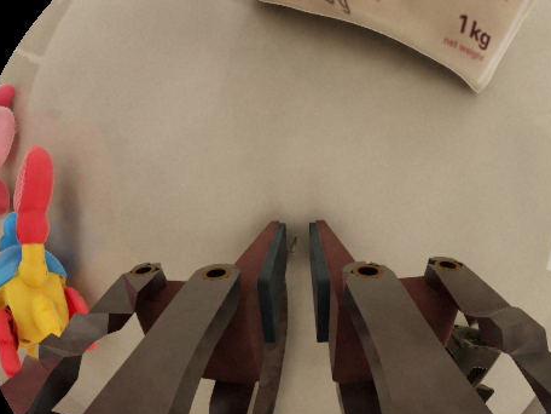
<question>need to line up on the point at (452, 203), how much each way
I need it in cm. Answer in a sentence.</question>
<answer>The lateral and vertical move bringing the gripper in line with the point at (452, 203) is 8.4cm to the right and 2.0cm up.</answer>
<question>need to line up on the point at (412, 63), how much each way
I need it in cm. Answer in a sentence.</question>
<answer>The lateral and vertical move bringing the gripper in line with the point at (412, 63) is 6.2cm to the right and 9.7cm up.</answer>
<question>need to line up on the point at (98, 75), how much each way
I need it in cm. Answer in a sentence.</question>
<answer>The lateral and vertical move bringing the gripper in line with the point at (98, 75) is 13.8cm to the left and 11.4cm up.</answer>
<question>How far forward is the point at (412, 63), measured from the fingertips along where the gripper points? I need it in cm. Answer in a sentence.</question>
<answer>The forward offset of the point at (412, 63) from the gripper's fingertips along the approach axis is 1.2cm.</answer>
